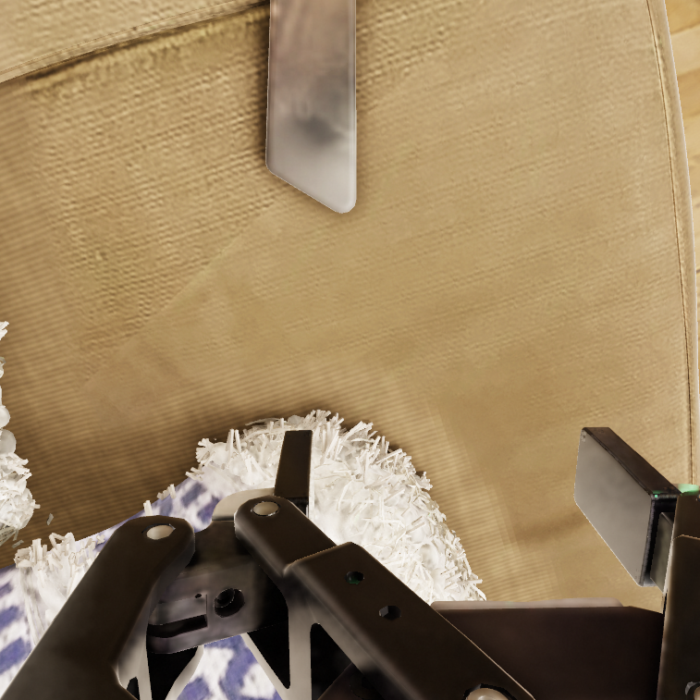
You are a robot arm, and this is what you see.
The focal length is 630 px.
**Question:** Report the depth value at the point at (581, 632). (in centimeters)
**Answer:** 8.9 centimeters.

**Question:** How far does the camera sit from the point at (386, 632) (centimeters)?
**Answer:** 8.0 centimeters.

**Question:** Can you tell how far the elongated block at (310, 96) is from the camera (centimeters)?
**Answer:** 33.0 centimeters.

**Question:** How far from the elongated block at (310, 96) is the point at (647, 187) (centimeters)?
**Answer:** 20.9 centimeters.

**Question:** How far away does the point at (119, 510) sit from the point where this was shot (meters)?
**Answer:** 0.452 meters.

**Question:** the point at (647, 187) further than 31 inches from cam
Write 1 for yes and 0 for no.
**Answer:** 0

